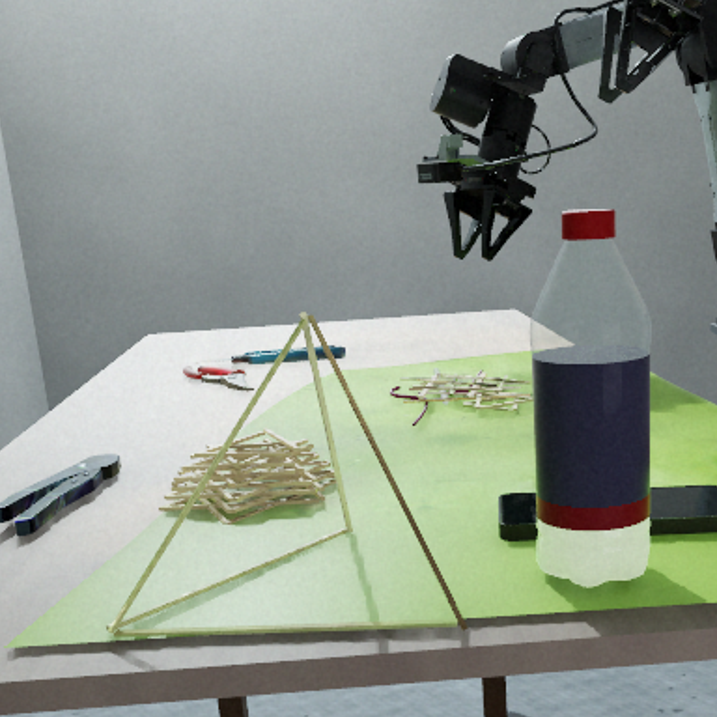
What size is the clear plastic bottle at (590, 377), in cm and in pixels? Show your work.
True size ~ 19.6 cm
Edges: (590, 239), (590, 586)
Apparent size = 586 - 239 = 347 px
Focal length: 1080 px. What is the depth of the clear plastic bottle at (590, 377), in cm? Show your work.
Distance from the camera = focal length * true size / apparent size = 1080 * 19.6 / 347 = 61.0 cm
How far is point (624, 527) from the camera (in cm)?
62.4
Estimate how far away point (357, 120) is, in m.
2.564
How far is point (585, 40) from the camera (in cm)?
133.4
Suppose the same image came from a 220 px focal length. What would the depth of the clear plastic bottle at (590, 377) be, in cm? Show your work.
Distance from the camera = focal length * true size / apparent size = 220 * 19.6 / 347 = 12.4 cm
